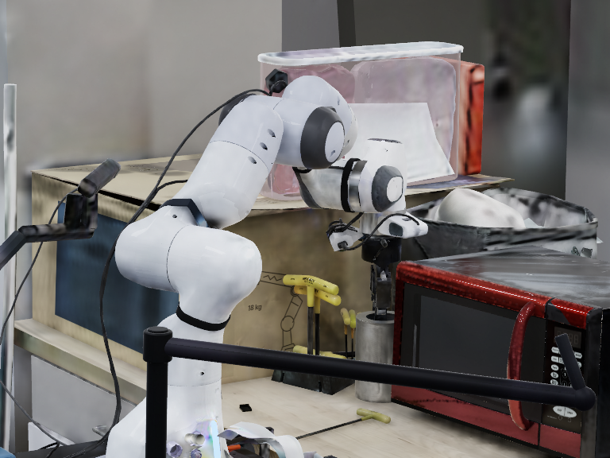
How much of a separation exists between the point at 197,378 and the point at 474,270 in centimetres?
67.4

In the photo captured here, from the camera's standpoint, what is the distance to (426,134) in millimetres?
4403

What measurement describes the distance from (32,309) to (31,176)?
28.8 centimetres

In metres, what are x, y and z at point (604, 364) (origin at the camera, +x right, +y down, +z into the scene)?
(0.498, 0.226, 3.636)

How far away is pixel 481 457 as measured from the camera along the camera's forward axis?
12.334ft

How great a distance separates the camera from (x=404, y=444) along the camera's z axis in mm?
3827

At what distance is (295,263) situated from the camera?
4237mm

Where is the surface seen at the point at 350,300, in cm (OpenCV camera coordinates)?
(9.1, 14.1, 432.8)

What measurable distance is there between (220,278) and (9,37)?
1.38 metres

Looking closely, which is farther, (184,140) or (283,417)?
(283,417)

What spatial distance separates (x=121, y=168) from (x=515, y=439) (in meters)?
1.27

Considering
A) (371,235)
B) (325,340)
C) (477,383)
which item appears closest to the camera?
(477,383)

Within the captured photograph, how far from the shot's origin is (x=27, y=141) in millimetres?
4632

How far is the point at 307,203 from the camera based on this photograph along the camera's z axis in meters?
4.03

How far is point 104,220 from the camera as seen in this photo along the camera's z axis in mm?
4373

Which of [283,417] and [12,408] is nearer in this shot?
[283,417]

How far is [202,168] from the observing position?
349.0 cm
